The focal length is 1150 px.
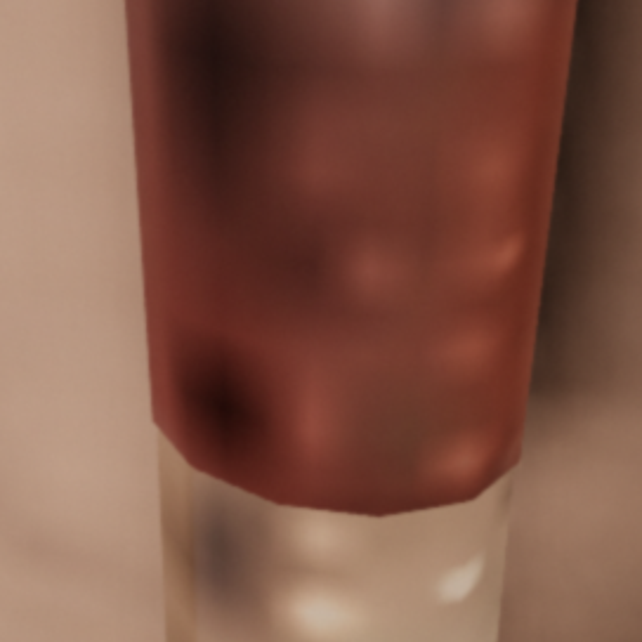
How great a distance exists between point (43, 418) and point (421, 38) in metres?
0.058

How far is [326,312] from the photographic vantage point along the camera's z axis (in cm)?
6.1

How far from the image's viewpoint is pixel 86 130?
0.085 m

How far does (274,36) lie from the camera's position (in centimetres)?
5.4

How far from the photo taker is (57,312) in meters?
0.094

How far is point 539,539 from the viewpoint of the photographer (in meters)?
0.089

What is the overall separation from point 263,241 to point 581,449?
35 mm

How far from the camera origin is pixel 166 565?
8.0 cm

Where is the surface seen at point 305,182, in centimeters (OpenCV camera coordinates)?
(-0.1, -0.7, 5.8)

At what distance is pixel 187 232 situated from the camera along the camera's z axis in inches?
2.46

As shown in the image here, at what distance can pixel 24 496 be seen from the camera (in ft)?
0.344

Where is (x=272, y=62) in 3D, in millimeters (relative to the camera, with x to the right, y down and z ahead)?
(-2, -12, 55)

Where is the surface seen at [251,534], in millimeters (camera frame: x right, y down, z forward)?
(-4, 13, 70)

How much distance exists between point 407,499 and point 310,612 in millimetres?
11

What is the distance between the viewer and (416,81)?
0.179 ft
